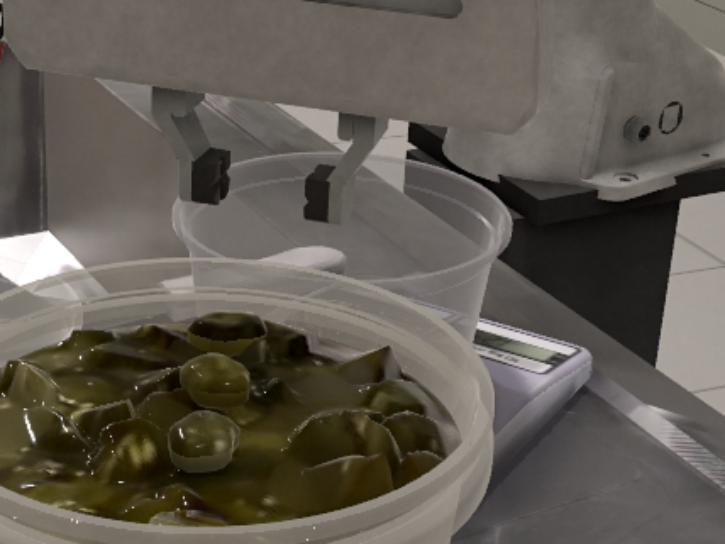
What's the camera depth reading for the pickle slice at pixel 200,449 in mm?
~566 mm

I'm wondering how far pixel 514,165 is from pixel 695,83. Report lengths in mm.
~140 mm

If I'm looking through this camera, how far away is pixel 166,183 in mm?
~1290 mm

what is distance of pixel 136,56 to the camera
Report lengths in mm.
~637 mm

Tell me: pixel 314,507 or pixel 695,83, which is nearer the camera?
pixel 314,507

